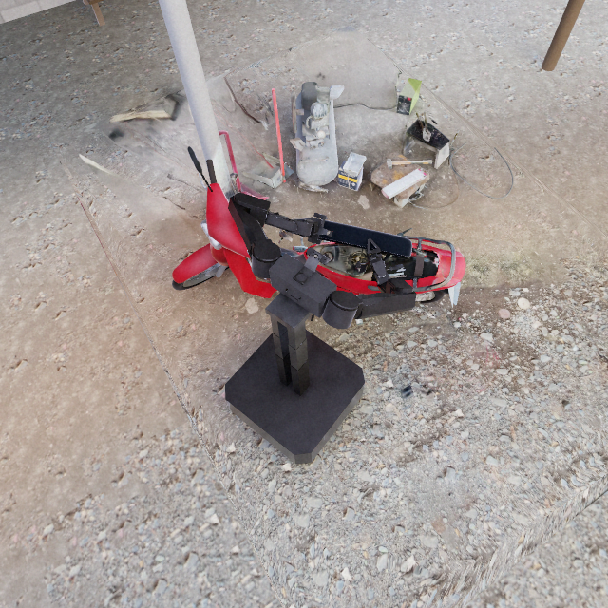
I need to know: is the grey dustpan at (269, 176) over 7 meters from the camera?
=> No
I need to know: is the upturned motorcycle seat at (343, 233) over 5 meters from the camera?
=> No
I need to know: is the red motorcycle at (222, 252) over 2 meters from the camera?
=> Yes
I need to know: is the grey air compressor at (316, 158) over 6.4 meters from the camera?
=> No
